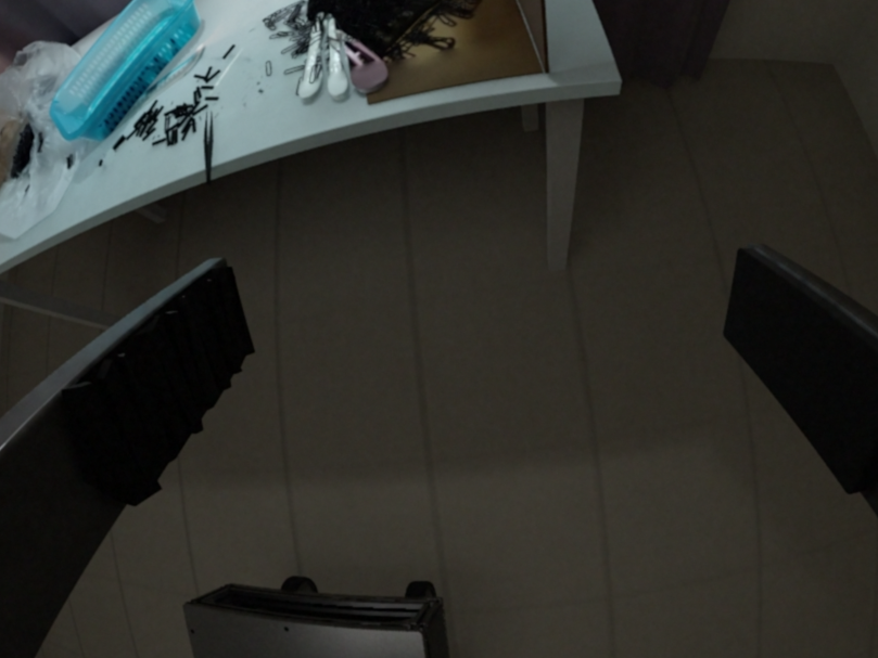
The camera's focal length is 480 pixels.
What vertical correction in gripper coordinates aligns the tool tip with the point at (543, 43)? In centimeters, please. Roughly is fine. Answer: Up: 10 centimeters
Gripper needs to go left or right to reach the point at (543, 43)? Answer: Right
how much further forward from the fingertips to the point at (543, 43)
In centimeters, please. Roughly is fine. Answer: Roughly 41 centimeters
